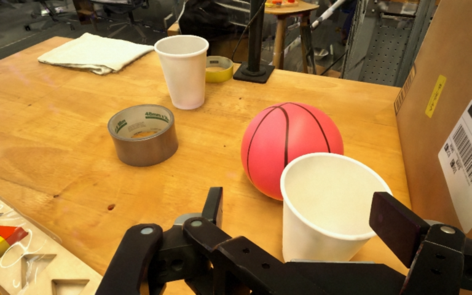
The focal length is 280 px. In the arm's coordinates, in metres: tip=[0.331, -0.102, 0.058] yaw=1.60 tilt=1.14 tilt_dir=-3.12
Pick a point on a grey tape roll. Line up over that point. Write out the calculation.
Grey tape roll: at (153, 153)
Going straight down, the gripper lands at: (270, 291)
Offset right in the image: about -0.151 m
Offset up in the image: about 0.168 m
Image right, in the arm's axes = (cos(yaw), sin(yaw)) = (cos(1.60), sin(1.60)) = (-0.029, 1.000)
Image up, in the arm's axes = (-sin(yaw), cos(yaw)) = (-1.000, -0.029)
Move = offset right * image right + offset up * image up = -0.151 * (-0.029, 1.000) + 0.168 * (-1.000, -0.029) = (-0.164, -0.156) m
Goal = tip + move = (0.331, -0.102) + (-0.164, -0.156) = (0.167, -0.258) m
Distance to move = sqrt((-0.164)^2 + (-0.156)^2) = 0.226 m
Lined up before the move (within 0.02 m)? 0.226 >= 0.02, so no
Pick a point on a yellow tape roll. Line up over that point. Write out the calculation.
Yellow tape roll: at (227, 75)
Going straight down, the gripper lands at: (270, 291)
Offset right in the image: about -0.061 m
Offset up in the image: about 0.425 m
Image right, in the arm's axes = (cos(yaw), sin(yaw)) = (cos(1.60), sin(1.60)) = (-0.029, 1.000)
Image up, in the arm's axes = (-sin(yaw), cos(yaw)) = (-1.000, -0.029)
Move = offset right * image right + offset up * image up = -0.061 * (-0.029, 1.000) + 0.425 * (-1.000, -0.029) = (-0.423, -0.073) m
Goal = tip + move = (0.331, -0.102) + (-0.423, -0.073) = (-0.092, -0.175) m
Distance to move = sqrt((-0.423)^2 + (-0.073)^2) = 0.429 m
Lined up before the move (within 0.02 m)? 0.429 >= 0.02, so no
